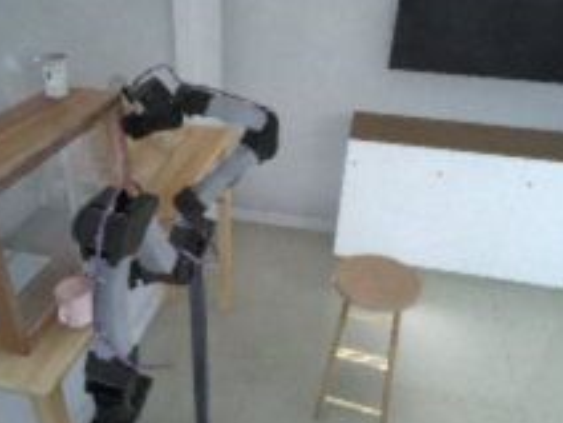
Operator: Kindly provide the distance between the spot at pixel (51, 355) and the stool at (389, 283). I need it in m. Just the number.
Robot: 1.21
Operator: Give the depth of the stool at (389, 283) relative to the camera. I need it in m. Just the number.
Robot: 1.90
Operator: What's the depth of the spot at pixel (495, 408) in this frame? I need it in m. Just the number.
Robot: 2.28
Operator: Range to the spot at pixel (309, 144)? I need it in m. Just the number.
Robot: 3.20
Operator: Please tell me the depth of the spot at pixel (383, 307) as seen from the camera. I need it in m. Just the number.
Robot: 1.78
